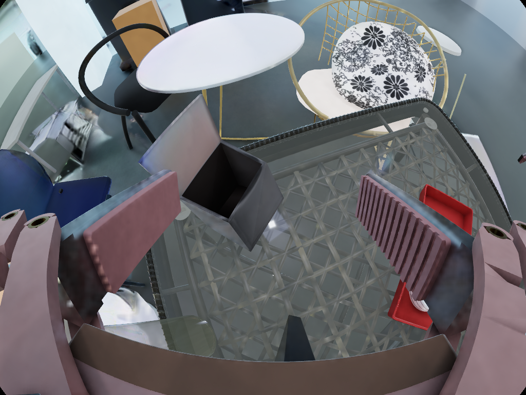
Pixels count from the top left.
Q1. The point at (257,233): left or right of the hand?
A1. left

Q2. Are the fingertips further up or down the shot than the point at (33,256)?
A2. up

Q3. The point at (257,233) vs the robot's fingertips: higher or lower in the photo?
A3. lower

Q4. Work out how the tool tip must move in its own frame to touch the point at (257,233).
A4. left 14 millimeters, down 104 millimeters, forward 133 millimeters

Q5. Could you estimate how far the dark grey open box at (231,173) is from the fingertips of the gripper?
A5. 182 millimeters

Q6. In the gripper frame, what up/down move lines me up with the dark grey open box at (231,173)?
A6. down 39 millimeters

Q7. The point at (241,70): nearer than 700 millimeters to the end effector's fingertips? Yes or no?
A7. yes

